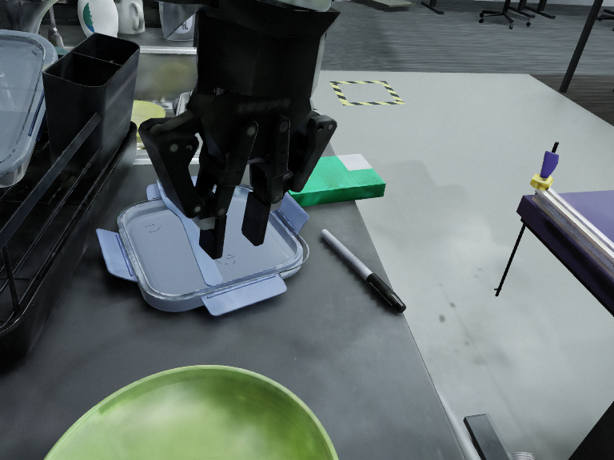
What's the depth to the marker at (348,254)?
Approximately 486 mm.
How do the point at (295,29) and the point at (148,362) compare, which is closer to the camera?
The point at (295,29).
For this image, determine the depth of the point at (265,355).
Approximately 387 mm.
I'm trying to tell which is farther from the camera, the point at (478,302) or the point at (440,395).
The point at (478,302).
Which of the point at (596,456) and the point at (277,208) is at the greater distance from the camera?
The point at (596,456).
